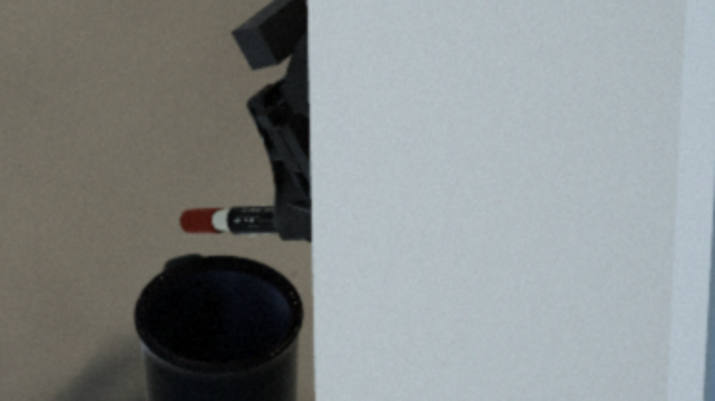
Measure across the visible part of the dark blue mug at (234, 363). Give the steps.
Physical span ~ 9.6 cm
Endpoints: (141, 359), (297, 367)
Apparent span = sqrt((297 - 141)**2 + (367 - 359)**2) = 156 px
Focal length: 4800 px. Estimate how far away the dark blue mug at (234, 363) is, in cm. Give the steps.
Distance from the camera = focal length * physical span / apparent span = 4800 * 9.6 / 156 = 295.4 cm
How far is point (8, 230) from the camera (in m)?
3.152
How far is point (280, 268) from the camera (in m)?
3.114
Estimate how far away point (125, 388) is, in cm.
303.4
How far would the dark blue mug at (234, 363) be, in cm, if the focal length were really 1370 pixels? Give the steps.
Distance from the camera = focal length * physical span / apparent span = 1370 * 9.6 / 156 = 84.3 cm
